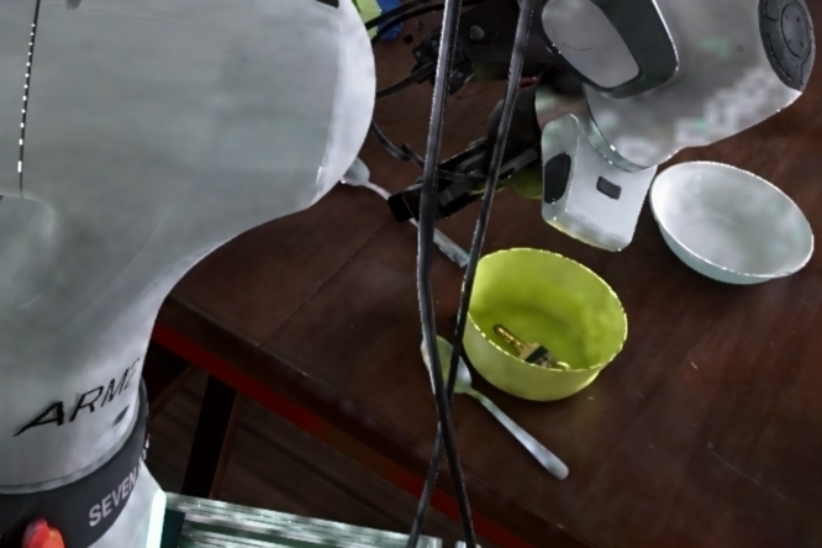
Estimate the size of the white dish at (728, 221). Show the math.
Real size ≈ 13.5 cm
Opposite edges: (651, 186), (805, 263)
Size in the image = √((805 - 651)² + (263 - 186)²) = 172 px
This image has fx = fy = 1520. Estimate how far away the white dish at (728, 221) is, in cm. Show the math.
Depth = focal length · real size / size in the image = 1520 · 13.5 / 172 = 119.3 cm
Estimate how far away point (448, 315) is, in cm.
110.4
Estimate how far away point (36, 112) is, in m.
0.534
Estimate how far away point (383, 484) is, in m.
1.959
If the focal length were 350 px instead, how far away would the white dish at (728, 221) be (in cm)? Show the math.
Depth = focal length · real size / size in the image = 350 · 13.5 / 172 = 27.5 cm
